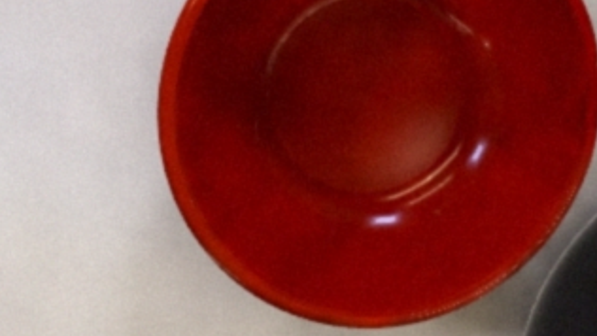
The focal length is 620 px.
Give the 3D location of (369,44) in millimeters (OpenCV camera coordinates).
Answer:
(31, -52, 259)

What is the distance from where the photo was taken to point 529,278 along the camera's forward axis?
0.308m

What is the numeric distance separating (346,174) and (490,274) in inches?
3.01

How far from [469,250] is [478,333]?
0.079 m

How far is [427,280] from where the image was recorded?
0.253 m

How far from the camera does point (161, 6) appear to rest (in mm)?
252

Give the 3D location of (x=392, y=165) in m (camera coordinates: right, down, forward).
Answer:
(0.044, -0.001, 0.277)

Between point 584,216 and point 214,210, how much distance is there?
19.1 cm

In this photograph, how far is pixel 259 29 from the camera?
9.77 inches

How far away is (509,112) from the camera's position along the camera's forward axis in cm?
26.3

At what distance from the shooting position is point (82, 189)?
26.9 cm

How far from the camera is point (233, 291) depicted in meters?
0.290

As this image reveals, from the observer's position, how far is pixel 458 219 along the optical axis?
26.9cm

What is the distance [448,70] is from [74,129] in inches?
6.03

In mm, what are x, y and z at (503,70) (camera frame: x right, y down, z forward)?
(90, -43, 259)

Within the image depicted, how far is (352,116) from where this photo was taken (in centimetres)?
26.7
